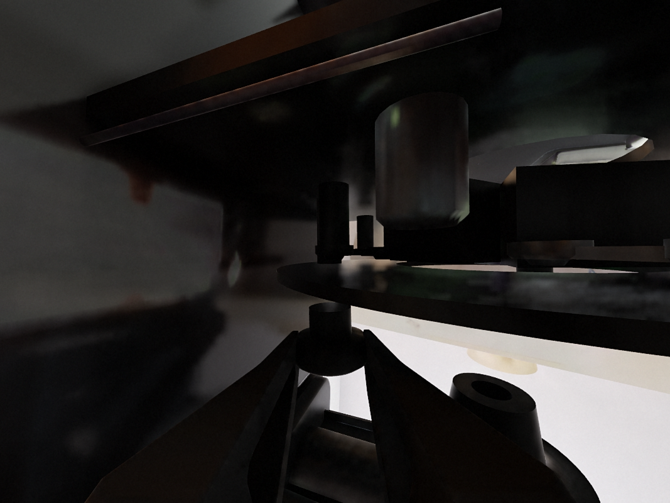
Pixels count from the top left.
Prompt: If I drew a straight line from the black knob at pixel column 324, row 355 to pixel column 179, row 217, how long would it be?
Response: around 0.07 m

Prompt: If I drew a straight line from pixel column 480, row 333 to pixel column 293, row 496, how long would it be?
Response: around 0.71 m

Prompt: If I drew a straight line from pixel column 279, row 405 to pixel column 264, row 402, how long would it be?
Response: around 0.03 m

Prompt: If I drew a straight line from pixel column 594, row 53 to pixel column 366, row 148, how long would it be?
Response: around 0.05 m

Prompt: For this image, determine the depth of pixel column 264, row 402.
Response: around 0.06 m

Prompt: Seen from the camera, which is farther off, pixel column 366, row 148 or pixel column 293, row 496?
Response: pixel column 293, row 496

